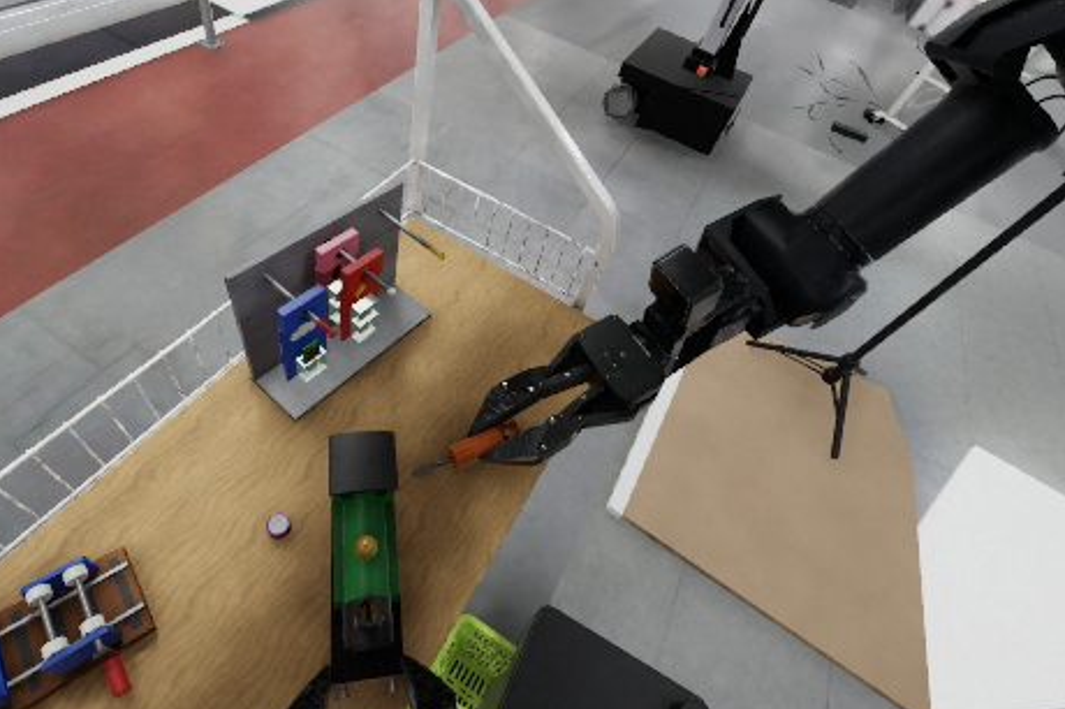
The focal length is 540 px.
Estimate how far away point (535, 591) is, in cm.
132.9
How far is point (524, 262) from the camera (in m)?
2.038
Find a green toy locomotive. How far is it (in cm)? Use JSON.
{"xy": [373, 541], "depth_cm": 36.2}
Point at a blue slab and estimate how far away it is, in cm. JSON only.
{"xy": [295, 341], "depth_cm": 43.8}
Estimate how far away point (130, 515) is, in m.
0.424
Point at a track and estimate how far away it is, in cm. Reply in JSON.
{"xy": [59, 633], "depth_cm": 36.4}
